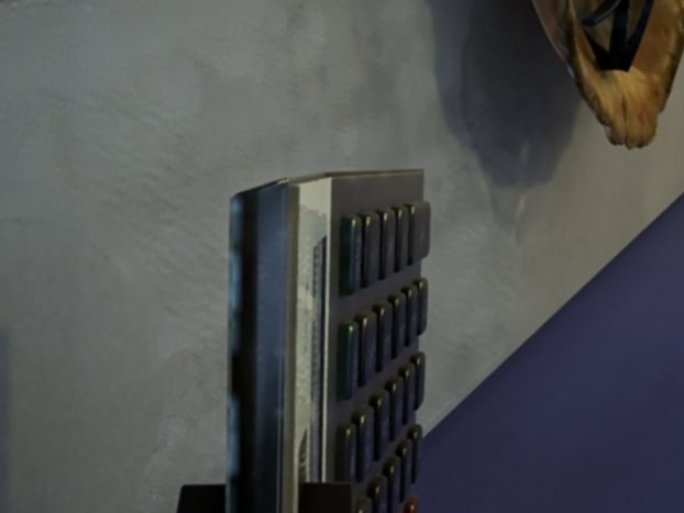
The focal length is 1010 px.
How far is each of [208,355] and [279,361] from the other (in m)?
0.226

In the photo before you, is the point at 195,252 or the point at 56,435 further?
the point at 195,252

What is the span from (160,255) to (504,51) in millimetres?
255

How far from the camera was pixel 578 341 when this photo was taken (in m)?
0.599

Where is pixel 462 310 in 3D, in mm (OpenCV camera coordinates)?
(58, 26, 490)

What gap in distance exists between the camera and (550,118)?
0.557 m

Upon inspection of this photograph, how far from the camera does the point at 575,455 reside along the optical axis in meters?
0.485

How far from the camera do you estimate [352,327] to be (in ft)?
0.551

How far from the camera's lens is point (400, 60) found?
0.416 m

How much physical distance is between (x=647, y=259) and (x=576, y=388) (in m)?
0.194

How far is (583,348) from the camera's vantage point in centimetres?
58.9

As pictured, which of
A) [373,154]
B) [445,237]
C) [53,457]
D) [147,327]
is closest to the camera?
[53,457]

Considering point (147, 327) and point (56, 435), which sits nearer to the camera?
point (56, 435)

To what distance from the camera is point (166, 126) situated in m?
0.304

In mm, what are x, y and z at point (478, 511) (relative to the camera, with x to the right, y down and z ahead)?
(61, 114, 451)

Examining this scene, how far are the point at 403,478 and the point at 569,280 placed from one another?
410 millimetres

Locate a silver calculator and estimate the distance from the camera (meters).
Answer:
(288,264), 0.110 meters

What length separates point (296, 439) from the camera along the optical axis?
0.379 feet
